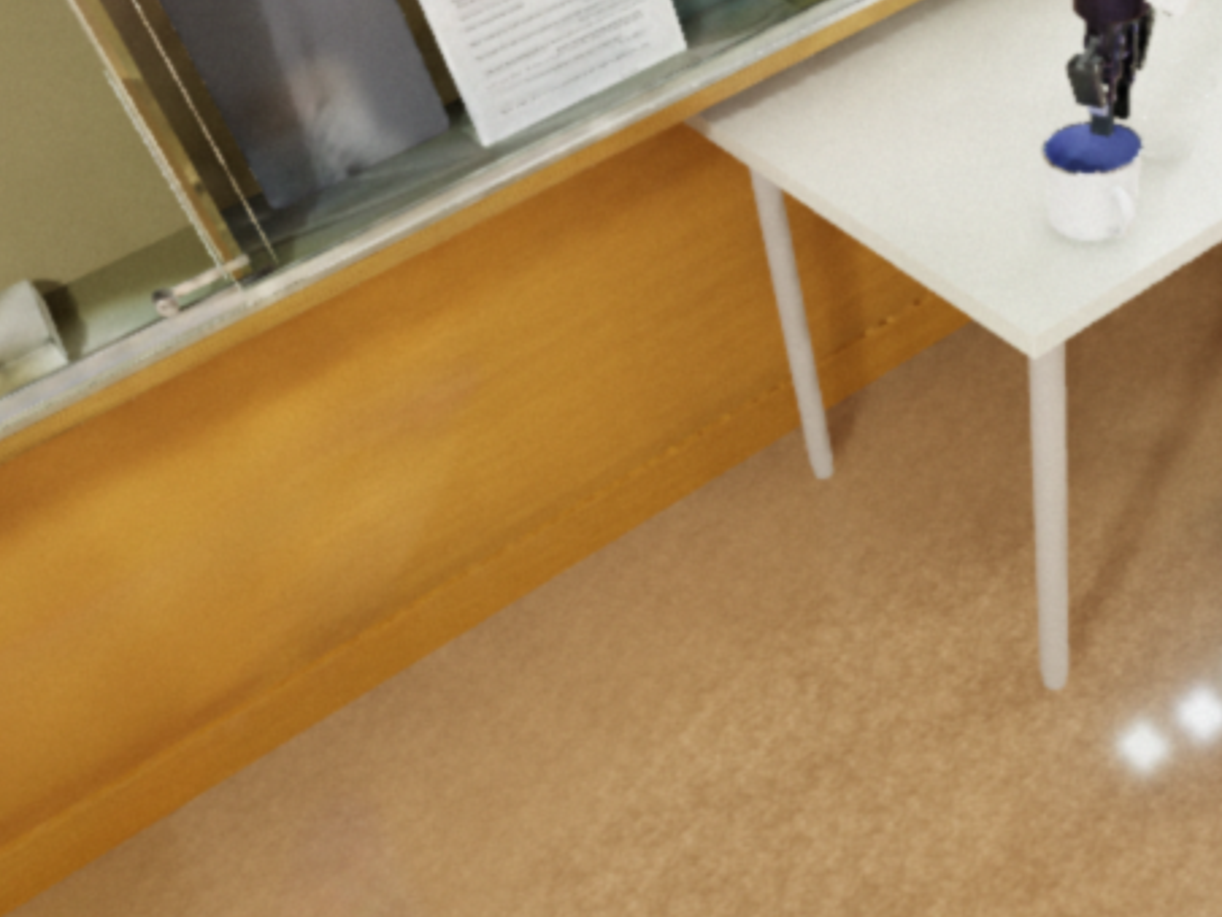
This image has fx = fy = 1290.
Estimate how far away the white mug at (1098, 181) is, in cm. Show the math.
Physical size ≈ 8.9 cm
Edge pixels: (1046, 181), (1138, 181)
Size in pixels = 1138 − 1046 = 92 px
Depth = focal length × physical size / size in pixels = 1290 × 8.9 / 92 = 124.8 cm
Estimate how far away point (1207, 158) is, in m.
1.40
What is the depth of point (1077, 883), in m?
1.64
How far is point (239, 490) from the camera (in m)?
1.76
